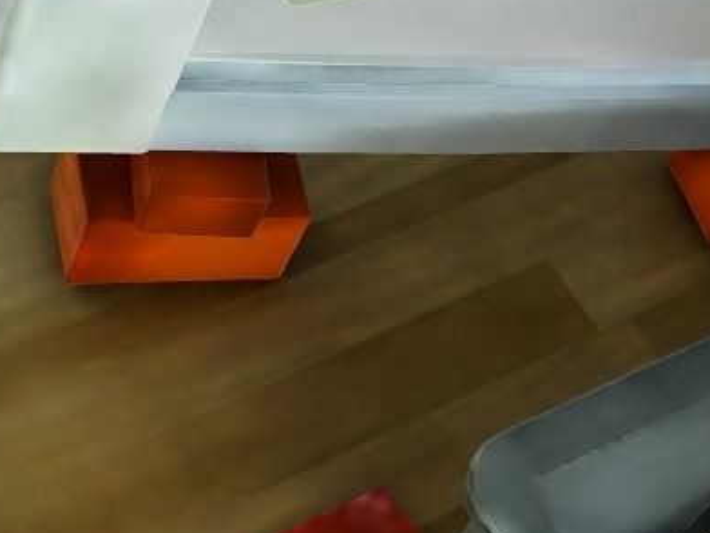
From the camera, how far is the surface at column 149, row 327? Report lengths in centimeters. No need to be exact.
Roughly 58 centimeters.
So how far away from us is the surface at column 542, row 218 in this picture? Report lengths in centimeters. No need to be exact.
Around 64 centimeters.
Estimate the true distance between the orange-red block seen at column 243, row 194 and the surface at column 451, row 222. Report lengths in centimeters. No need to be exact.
My estimate is 10 centimeters.
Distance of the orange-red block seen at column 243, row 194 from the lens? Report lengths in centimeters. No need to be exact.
About 54 centimeters from the camera.
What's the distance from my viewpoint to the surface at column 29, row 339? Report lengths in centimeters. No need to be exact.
Its depth is about 56 centimeters.
